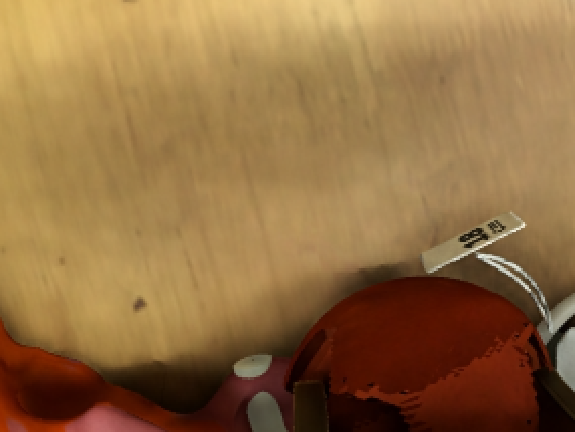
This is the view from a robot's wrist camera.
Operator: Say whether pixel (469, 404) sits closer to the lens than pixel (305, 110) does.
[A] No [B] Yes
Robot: B
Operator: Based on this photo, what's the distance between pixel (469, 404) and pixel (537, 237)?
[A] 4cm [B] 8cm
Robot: B
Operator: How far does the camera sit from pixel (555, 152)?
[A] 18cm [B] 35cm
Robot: A
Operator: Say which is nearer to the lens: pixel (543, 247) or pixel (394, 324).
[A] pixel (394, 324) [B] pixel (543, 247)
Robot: A
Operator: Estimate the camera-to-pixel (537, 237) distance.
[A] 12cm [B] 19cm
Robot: B
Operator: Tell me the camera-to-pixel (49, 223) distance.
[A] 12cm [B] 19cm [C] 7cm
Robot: B
